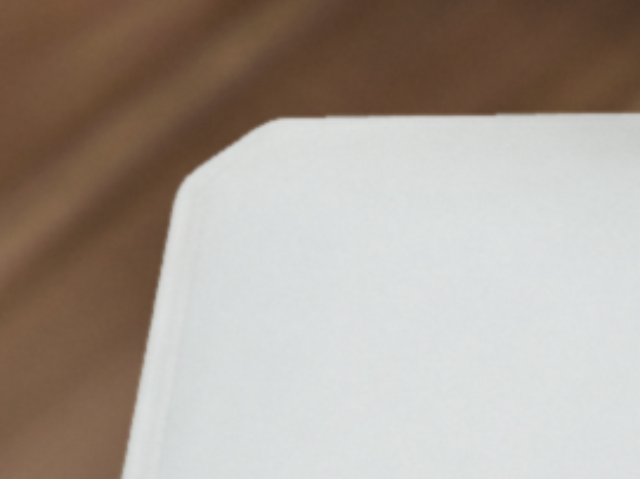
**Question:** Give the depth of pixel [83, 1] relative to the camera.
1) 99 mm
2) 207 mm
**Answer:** 2) 207 mm

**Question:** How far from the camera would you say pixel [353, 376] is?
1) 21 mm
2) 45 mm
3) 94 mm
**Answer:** 3) 94 mm

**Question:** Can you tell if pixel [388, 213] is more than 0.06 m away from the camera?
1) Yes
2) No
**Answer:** 1) Yes

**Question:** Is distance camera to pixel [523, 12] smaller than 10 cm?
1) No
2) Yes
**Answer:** 1) No

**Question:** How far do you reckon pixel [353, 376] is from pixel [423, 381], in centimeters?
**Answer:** 0.4 cm

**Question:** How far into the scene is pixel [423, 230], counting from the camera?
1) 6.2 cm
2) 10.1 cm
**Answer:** 2) 10.1 cm

